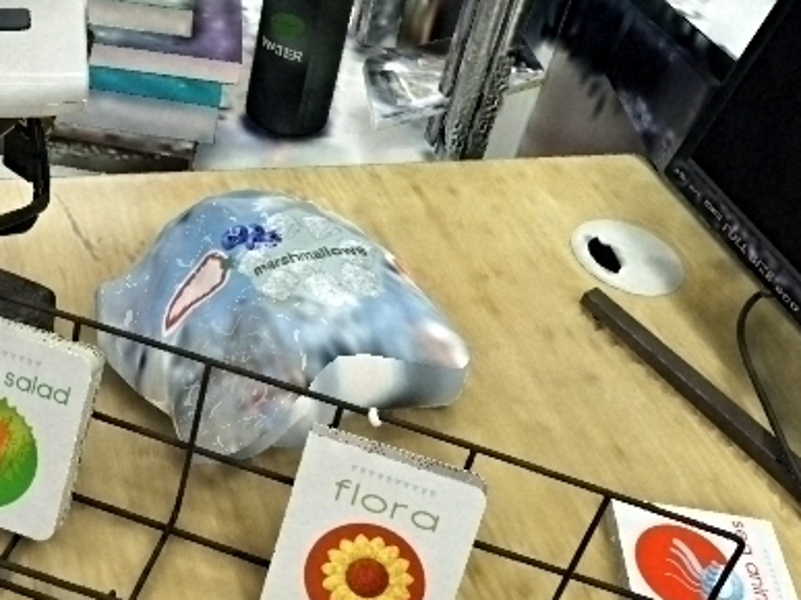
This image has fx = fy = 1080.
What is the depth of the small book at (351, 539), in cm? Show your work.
Physical span ≈ 8.9 cm
Opposite edges: (284, 517), (461, 576)
Span in the image = √((461 - 284)² + (576 - 517)²) = 187 px
Distance from the camera = focal length × physical span / span in the image = 1080 × 8.9 / 187 = 51.4 cm
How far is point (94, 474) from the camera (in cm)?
58.9
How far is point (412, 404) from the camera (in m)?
0.670
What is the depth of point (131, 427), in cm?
55.5
